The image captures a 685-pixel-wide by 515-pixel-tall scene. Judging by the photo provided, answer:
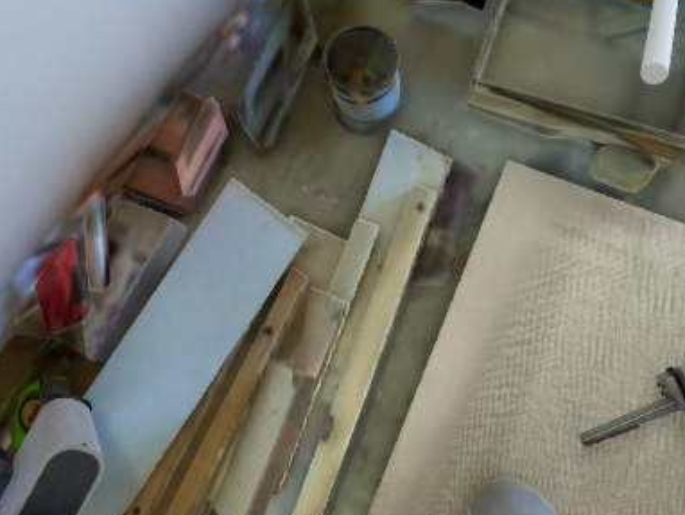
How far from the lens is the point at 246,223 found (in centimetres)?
68.2

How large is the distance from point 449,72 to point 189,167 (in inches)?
11.96

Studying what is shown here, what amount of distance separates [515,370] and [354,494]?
7.80 inches

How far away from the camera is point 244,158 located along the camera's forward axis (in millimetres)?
769

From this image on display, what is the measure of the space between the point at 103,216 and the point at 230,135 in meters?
0.16

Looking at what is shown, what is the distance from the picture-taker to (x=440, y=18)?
767mm

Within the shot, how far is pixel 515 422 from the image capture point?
26.73 inches

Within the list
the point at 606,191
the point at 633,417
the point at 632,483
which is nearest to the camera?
the point at 633,417

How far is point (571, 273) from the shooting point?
692 millimetres

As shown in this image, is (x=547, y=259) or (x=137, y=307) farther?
(x=137, y=307)

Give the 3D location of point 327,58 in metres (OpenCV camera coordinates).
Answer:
(-0.016, -0.203, 0.685)

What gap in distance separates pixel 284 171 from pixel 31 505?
1.292 feet

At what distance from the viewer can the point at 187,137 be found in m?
0.73

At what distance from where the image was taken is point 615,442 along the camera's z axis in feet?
2.19

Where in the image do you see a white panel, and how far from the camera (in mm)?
(244, 235), 682 mm

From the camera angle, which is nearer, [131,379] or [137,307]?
[131,379]

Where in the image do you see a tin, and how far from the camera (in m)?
(372, 85), 0.675 m

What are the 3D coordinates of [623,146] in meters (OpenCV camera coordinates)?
(0.285, -0.114, 0.698)

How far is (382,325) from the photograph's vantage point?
0.69m
